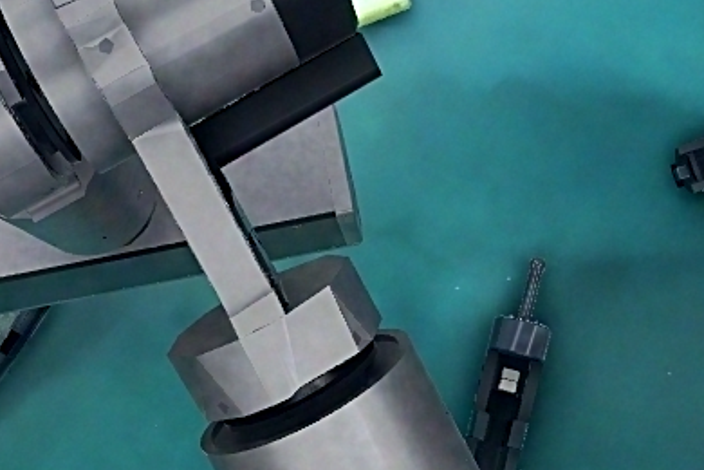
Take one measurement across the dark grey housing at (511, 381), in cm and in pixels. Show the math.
True size ≈ 2.6 cm
Edge pixels: (480, 374), (535, 388)
Apparent size = √((535 − 480)² + (388 − 374)²) = 57 px
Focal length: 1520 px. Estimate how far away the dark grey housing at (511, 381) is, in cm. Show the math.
Depth = focal length × true size ÷ apparent size = 1520 × 2.6 ÷ 57 = 69.3 cm
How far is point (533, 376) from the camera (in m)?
0.703
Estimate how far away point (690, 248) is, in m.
0.722
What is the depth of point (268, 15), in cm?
34.3
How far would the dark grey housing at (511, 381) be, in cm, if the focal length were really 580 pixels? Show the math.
Depth = focal length × true size ÷ apparent size = 580 × 2.6 ÷ 57 = 26.5 cm
